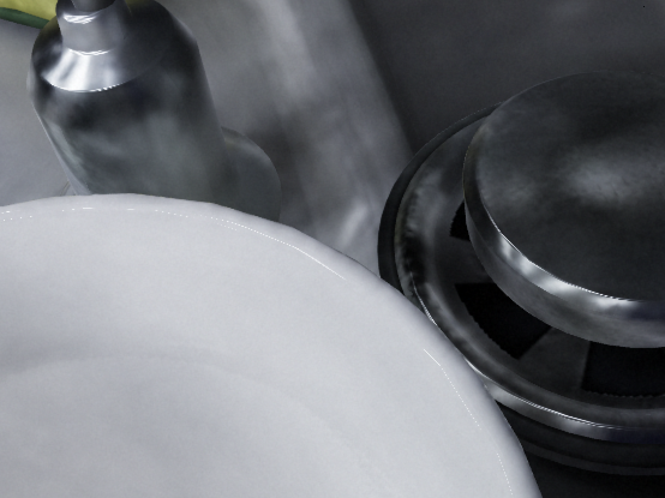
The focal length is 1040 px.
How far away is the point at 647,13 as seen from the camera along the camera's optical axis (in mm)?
234

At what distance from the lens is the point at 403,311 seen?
0.290 ft

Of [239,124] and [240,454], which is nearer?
[240,454]

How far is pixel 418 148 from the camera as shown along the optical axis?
0.701ft

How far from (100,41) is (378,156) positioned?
0.065 m

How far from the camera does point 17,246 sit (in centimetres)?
10.2

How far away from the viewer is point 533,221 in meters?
0.157

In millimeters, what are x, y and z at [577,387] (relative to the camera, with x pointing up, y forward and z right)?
(-21, 164, 38)

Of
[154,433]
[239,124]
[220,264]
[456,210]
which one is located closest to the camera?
[220,264]

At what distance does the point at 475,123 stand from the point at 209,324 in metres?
0.103

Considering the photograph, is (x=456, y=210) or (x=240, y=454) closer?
(x=240, y=454)

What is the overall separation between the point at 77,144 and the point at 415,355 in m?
0.103

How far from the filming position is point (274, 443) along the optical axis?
0.119 m

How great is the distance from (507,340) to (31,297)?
0.088m

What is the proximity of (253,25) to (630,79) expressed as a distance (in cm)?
9.9

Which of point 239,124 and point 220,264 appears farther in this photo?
point 239,124

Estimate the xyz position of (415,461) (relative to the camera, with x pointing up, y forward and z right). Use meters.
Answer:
(-0.018, 0.091, 0.007)

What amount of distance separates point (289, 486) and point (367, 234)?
0.079 m

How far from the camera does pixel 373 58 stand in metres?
0.228

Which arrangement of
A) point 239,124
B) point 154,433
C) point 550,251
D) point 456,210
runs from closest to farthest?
1. point 154,433
2. point 550,251
3. point 456,210
4. point 239,124

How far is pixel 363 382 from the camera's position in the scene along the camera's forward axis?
3.71 inches

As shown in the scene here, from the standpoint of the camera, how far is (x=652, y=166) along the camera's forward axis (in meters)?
0.162

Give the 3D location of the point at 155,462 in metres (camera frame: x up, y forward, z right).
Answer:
(-0.027, 0.130, -0.022)
